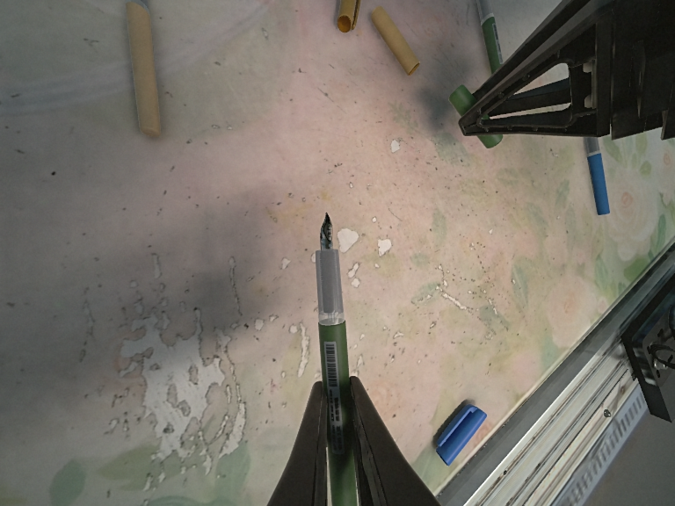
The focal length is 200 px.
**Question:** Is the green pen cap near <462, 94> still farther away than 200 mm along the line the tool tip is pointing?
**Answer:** Nope.

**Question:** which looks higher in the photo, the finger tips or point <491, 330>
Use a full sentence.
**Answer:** In the photo, point <491, 330> appears higher than the finger tips.

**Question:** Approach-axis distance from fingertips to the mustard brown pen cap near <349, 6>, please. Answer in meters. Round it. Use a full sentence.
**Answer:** Along the tool axis, the mustard brown pen cap near <349, 6> sits beyond the tool tip by 0.16 m.

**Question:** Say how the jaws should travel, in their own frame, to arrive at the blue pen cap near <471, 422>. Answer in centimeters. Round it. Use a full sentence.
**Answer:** Using the gripper's own axes, the move from the fingertips to the blue pen cap near <471, 422> is 13 cm right, 12 cm down and 5 cm forward.

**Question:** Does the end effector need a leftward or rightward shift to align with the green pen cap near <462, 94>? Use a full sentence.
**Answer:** Relative to the end effector, the green pen cap near <462, 94> falls on the right.

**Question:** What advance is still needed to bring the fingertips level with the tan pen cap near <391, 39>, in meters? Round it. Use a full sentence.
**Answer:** Along the tool axis, the tan pen cap near <391, 39> sits beyond the tool tip by 0.17 m.

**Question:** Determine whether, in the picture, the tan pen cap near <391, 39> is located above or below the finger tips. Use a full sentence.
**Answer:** In the picture, the tan pen cap near <391, 39> is above the finger tips.

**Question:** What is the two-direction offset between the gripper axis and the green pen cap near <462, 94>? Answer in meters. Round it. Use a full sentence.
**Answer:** In the gripper frame, pointing the fingers straight at the green pen cap near <462, 94> calls for a shift of 0.11 m right and 0.15 m up.

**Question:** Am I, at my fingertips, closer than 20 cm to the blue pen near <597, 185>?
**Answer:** Nope.

